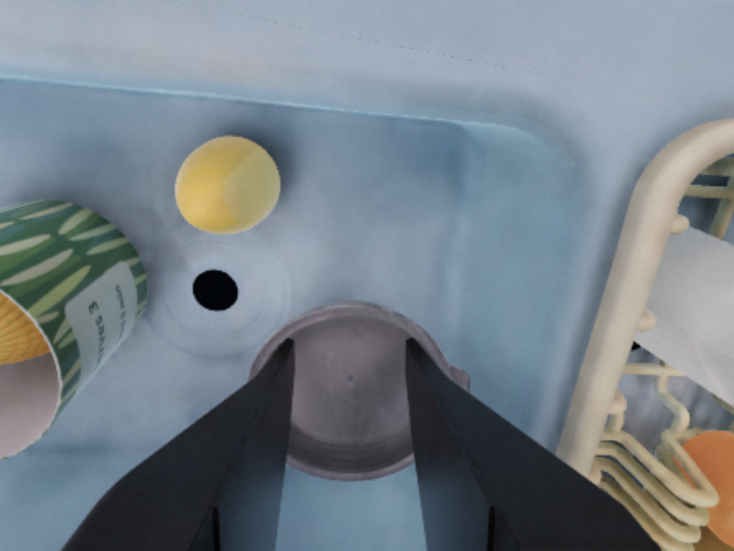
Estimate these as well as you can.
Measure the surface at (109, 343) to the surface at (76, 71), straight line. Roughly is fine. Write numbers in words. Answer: Eight centimetres
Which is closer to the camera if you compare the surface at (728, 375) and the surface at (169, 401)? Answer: The surface at (728, 375)
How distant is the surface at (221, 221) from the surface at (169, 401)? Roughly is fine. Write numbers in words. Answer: Eleven centimetres
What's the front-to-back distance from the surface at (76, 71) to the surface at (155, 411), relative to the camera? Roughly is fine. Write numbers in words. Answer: Ten centimetres
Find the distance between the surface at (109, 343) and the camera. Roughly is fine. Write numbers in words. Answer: Thirteen centimetres
